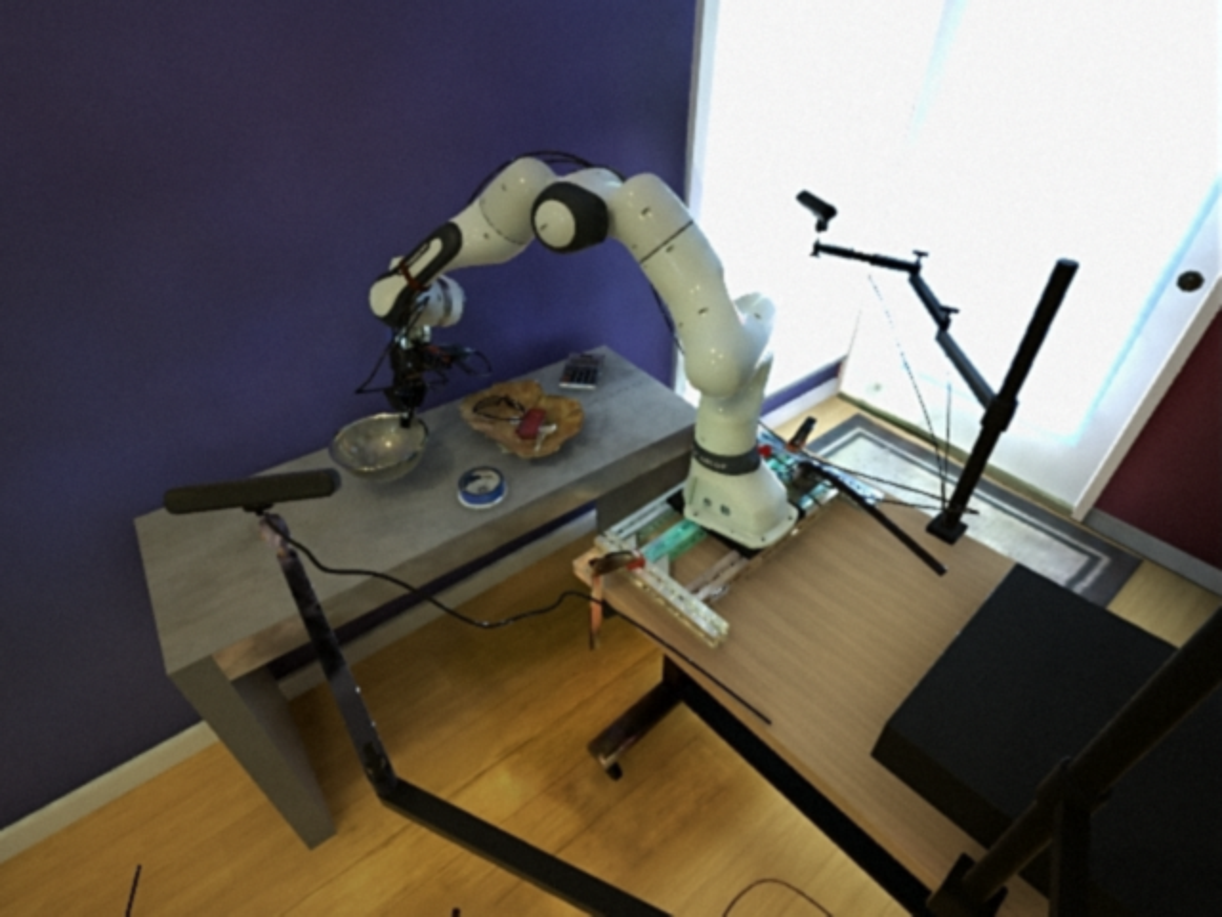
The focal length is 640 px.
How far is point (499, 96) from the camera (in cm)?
134.6
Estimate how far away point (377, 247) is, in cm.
134.5
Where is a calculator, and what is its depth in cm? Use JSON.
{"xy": [573, 375], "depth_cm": 169.9}
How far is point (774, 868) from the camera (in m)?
1.478
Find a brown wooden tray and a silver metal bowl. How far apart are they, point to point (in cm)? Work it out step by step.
Brown wooden tray: at (569, 426), depth ≈ 148.2 cm
Silver metal bowl: at (400, 451), depth ≈ 139.7 cm
Difference in the image plane ≈ 37.2 cm
Depth difference = 148.2 - 139.7 = 8.5 cm
Straight-line distance = sqrt(difference in the image plane^2 + depth difference^2) = sqrt(37.2^2 + 8.5^2) = 38.2 cm
